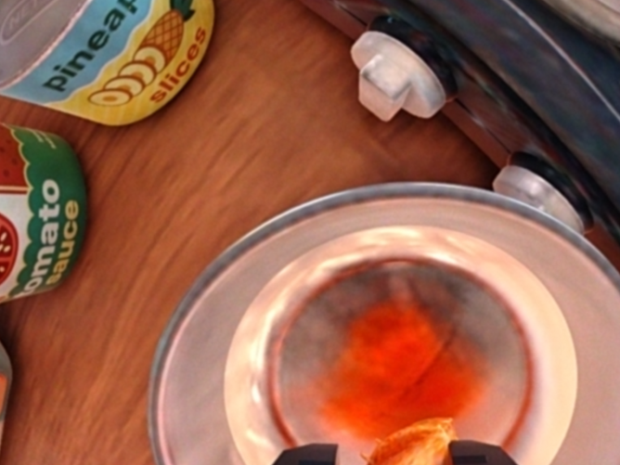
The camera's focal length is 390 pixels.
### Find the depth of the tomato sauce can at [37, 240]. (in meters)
0.107 m.

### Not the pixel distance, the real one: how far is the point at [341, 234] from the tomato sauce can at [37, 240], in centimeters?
10.0 cm.

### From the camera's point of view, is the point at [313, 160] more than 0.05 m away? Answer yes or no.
Yes.

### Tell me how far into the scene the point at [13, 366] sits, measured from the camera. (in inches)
5.8 in.

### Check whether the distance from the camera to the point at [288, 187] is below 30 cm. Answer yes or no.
Yes.

